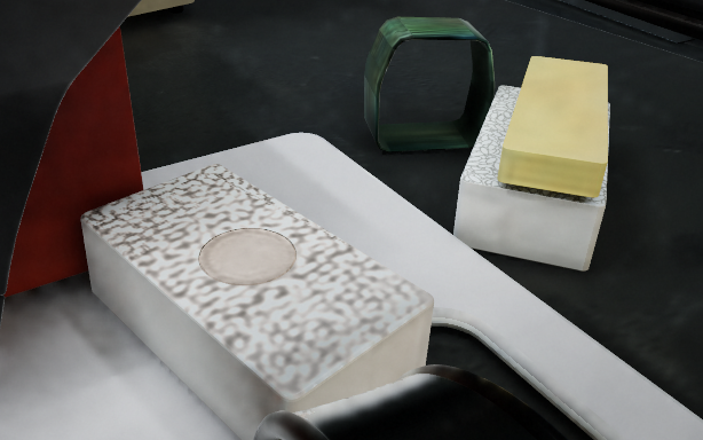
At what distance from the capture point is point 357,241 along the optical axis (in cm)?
18.0

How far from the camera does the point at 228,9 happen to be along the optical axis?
0.364 m

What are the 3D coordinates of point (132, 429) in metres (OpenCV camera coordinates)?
(-0.041, 0.039, 0.127)

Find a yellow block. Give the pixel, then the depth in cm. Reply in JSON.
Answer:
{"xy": [551, 119], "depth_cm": 18.4}

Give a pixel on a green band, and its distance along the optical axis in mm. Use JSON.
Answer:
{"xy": [460, 134], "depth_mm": 245}

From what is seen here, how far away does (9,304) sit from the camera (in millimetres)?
154

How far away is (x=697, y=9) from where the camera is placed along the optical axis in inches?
13.87

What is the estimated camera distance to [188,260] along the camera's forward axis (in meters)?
0.134

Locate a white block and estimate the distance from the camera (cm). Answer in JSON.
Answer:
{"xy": [228, 289], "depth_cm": 12.8}

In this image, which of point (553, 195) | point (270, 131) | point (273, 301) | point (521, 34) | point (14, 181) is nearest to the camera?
point (14, 181)

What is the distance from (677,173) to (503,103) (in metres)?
0.066

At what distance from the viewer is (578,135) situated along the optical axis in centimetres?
17.6

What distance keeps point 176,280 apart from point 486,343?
7.0cm

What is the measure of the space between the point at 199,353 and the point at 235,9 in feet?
0.915

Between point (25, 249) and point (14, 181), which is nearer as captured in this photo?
point (14, 181)

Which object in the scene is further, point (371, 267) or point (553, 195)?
point (553, 195)

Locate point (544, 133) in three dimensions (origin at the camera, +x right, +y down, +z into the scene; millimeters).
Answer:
(50, -22, 176)

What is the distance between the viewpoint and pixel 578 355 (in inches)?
5.82

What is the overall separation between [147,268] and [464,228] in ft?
0.292

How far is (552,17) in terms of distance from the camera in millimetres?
375
